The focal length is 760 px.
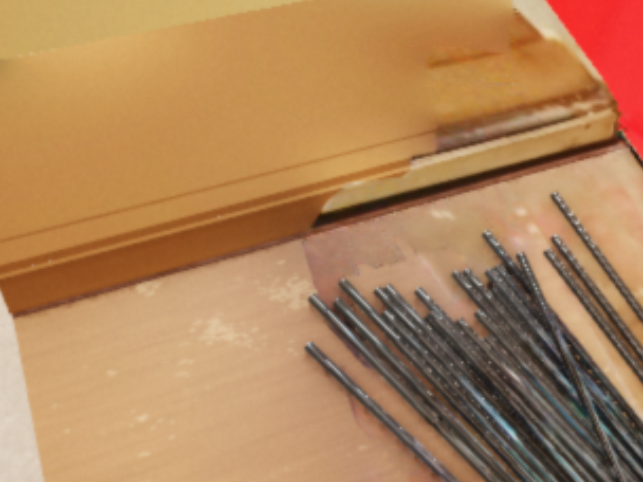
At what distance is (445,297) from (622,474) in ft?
0.786

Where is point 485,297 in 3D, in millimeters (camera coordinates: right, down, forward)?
(166, 57, 756)

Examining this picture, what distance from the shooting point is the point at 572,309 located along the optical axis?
75.8 cm

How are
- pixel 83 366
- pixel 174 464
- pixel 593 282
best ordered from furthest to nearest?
1. pixel 593 282
2. pixel 83 366
3. pixel 174 464

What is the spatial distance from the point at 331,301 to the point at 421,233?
0.129 meters

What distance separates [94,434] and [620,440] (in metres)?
0.475

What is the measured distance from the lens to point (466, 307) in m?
0.759

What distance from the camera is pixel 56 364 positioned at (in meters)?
0.720

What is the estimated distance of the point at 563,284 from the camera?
776 mm

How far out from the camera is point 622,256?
31.35 inches

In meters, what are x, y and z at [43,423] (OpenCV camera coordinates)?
(-0.244, 0.163, 0.688)

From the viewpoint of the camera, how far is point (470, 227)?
815 millimetres

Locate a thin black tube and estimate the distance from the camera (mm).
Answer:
[586,242], 798 mm

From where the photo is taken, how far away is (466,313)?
2.475 feet

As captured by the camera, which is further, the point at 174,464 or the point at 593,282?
the point at 593,282

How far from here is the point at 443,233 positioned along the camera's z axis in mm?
810

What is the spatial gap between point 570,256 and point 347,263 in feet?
0.770
